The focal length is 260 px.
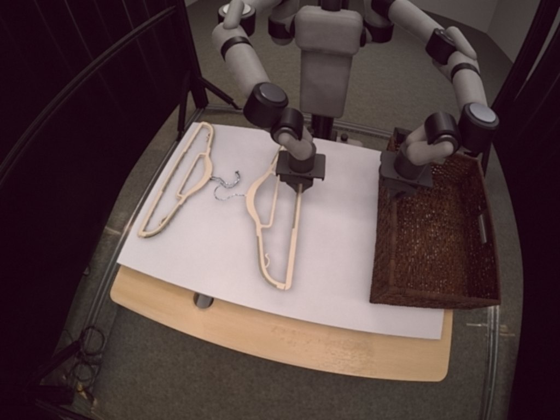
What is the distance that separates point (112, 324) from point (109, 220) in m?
0.631

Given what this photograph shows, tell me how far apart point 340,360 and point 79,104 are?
61.68 inches

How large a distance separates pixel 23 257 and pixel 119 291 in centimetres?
84.5

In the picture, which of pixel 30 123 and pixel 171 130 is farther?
pixel 171 130

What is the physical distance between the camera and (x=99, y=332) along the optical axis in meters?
1.030

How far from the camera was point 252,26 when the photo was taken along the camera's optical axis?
1.644 feet

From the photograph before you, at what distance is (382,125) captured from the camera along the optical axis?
5.655ft

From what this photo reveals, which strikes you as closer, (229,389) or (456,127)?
(456,127)

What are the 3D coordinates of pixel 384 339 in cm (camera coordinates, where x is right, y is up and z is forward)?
(22.2, -27.7, 48.8)

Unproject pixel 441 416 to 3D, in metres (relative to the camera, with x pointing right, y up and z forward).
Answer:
(0.748, -0.955, 0.794)

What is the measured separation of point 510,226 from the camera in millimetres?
1275

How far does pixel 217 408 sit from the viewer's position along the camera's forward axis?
890 mm

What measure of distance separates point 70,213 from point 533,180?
275.2 cm

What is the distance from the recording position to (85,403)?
815 mm

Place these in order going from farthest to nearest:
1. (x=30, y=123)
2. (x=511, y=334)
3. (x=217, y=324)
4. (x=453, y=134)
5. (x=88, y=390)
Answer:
1. (x=511, y=334)
2. (x=88, y=390)
3. (x=30, y=123)
4. (x=217, y=324)
5. (x=453, y=134)

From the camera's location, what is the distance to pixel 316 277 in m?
0.550

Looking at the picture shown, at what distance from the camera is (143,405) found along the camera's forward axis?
87.1cm
